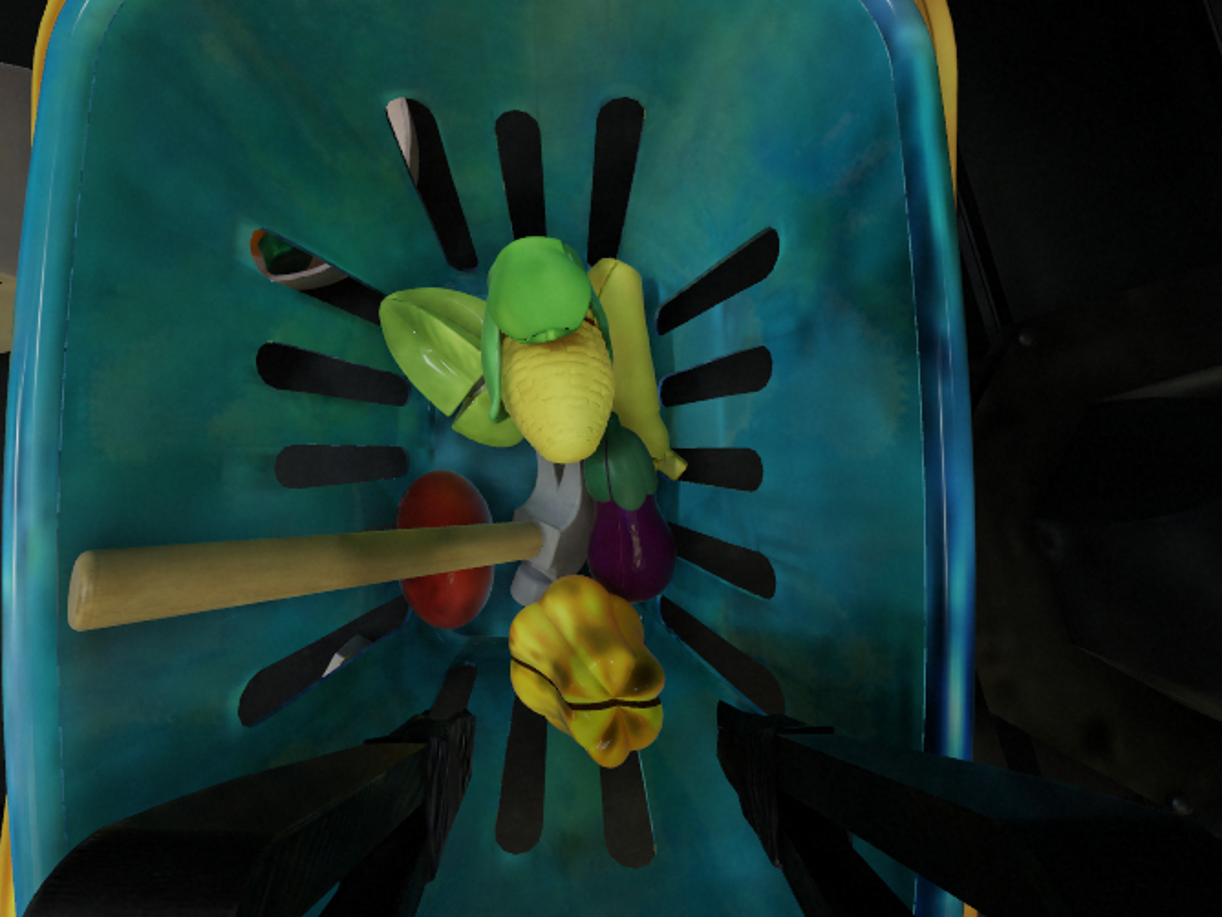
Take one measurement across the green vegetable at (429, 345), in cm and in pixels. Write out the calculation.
Actual size ≈ 4.5 cm
Endpoints: (427, 398), (433, 287)
Size in pixels = √((433 − 427)² + (398 − 287)²) = 111 px
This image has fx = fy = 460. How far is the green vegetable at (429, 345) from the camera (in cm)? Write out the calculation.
Depth = focal length × actual size / size in pixels = 460 × 4.5 / 111 = 18.6 cm
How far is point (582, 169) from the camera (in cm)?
15.5
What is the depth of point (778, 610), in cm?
13.1
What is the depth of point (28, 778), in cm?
8.4
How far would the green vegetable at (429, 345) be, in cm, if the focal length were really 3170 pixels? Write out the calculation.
Depth = focal length × actual size / size in pixels = 3170 × 4.5 / 111 = 128.5 cm
